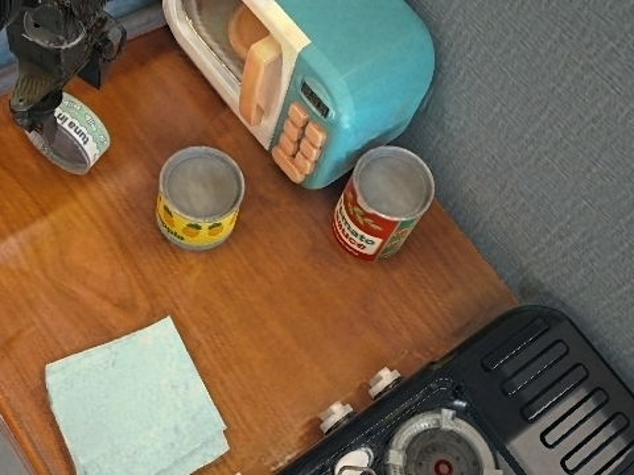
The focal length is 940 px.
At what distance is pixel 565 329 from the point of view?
0.758 metres

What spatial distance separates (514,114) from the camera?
0.707 metres

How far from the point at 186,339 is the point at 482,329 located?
0.233 metres

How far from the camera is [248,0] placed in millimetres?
703

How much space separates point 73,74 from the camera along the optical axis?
2.262 ft

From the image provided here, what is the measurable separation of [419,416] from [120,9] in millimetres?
469

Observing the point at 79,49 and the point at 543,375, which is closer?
the point at 79,49

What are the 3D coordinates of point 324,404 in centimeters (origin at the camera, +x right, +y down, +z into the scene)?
(0.6, 13.0, 73.8)

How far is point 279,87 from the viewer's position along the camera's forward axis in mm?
742

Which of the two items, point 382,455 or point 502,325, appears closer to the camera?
point 382,455

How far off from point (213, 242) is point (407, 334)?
17.6cm

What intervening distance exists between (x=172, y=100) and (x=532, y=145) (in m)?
0.314

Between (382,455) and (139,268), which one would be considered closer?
(382,455)

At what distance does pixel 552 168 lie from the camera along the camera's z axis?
70.3 cm

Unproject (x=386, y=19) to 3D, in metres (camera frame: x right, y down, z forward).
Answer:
(0.052, -0.165, 0.713)

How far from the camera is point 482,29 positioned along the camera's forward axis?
687 millimetres

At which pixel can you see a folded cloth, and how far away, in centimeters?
[152,380], 71.3 centimeters

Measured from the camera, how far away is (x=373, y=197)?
0.736 m

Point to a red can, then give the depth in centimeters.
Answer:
(392, 174), 74.8 centimeters
